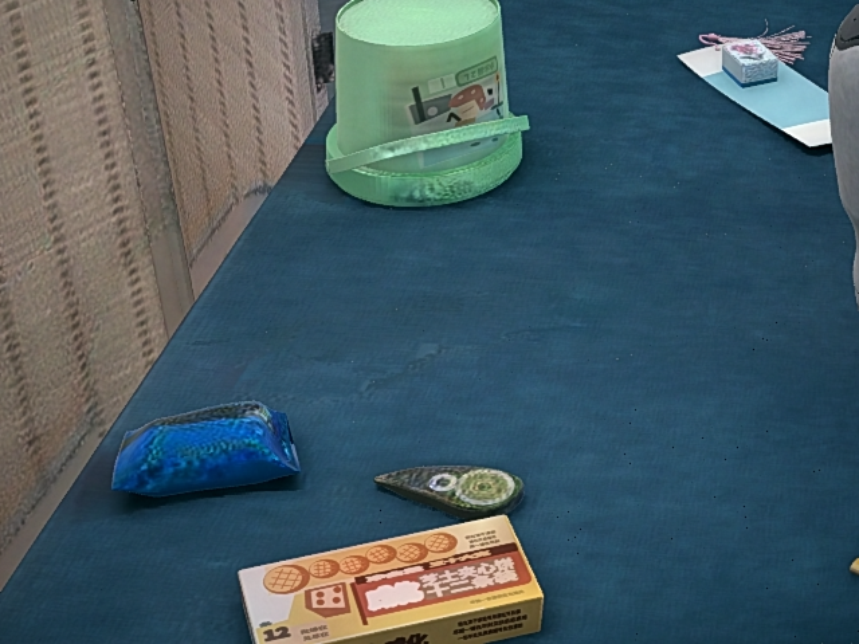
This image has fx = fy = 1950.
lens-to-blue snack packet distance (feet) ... 3.7
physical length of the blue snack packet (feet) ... 0.4
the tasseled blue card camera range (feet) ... 4.9
